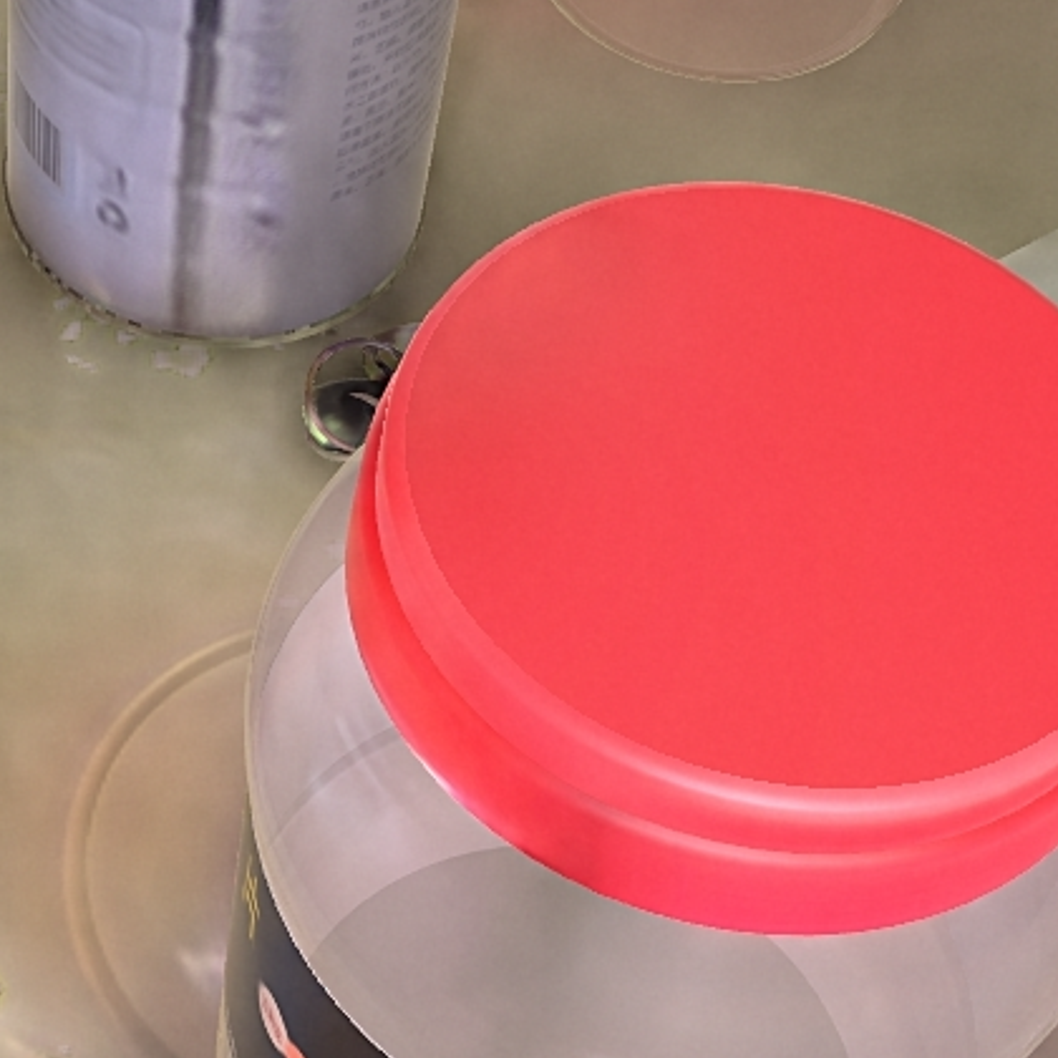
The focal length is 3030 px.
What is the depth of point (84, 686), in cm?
64.6
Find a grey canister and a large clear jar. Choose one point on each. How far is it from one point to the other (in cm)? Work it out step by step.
Grey canister: at (253, 109), depth ≈ 63.7 cm
Large clear jar: at (923, 505), depth ≈ 43.2 cm
Difference in the image plane ≈ 13.4 cm
Depth difference = 63.7 - 43.2 = 20.5 cm
Straight-line distance = √(difference in the image plane² + depth difference²) = √(13.4² + 20.5²) = 24.5 cm
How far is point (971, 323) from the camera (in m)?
0.453
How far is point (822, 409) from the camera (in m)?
0.441
